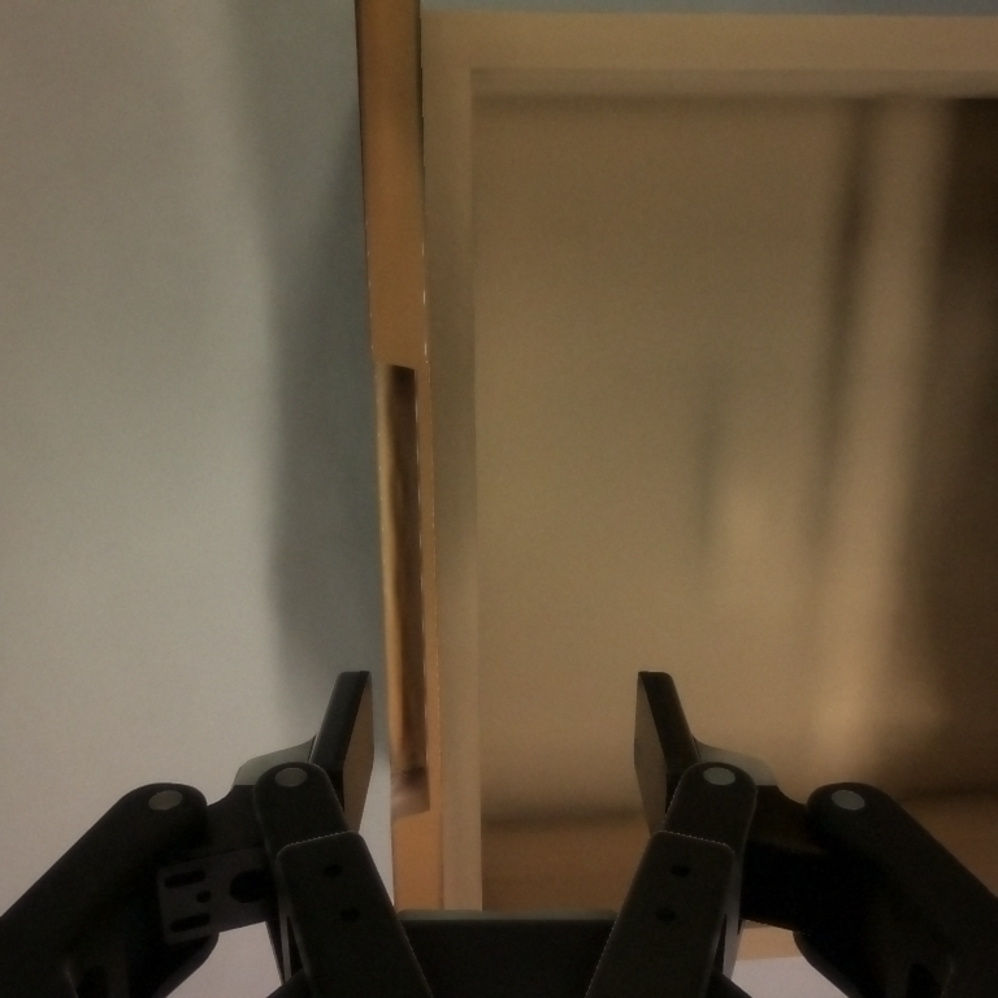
<question>The spot at pixel (636, 65): lateral and vertical shift needed to align the TCP, in cm? Tell me briefly.</question>
<answer>3.3cm to the right and 13.2cm up should do it.</answer>
<question>On which side, left or right, of the fingers is the spot at pixel (307, 702)? Tell me briefly.</question>
<answer>Left for the spot at pixel (307, 702).</answer>
<question>how far ahead along the gripper direction is the spot at pixel (636, 65)
Report lengths in cm. Tell me briefly.</question>
<answer>About 8.2cm.</answer>
